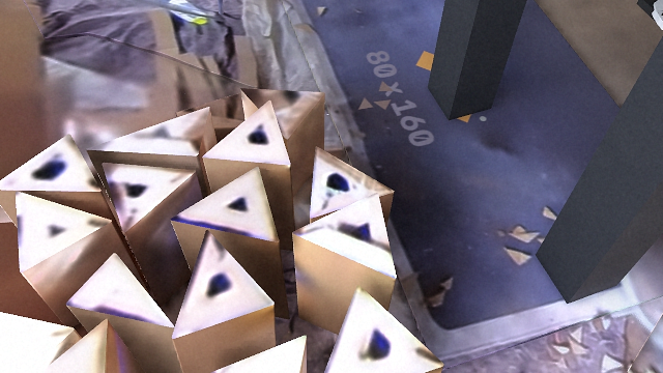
Question: Along the viewing direction, how far away is the spot at (180,209)?
Answer: 1.26 meters

Question: Which one is less deep in the scene, the spot at (435,214) or the spot at (582,364)?
Answer: the spot at (582,364)

Question: So how far away from us is the spot at (383,91) in this picture?
Answer: 1.81 meters

Question: Is the spot at (215,229) located more distant from the camera compared to the spot at (50,362)?
Answer: yes

Question: Along the viewing direction, how far away is the spot at (342,348)?
Answer: 0.96 meters

Question: What's the spatial distance between the spot at (342,348) and the spot at (435,214)?
Answer: 0.67 meters

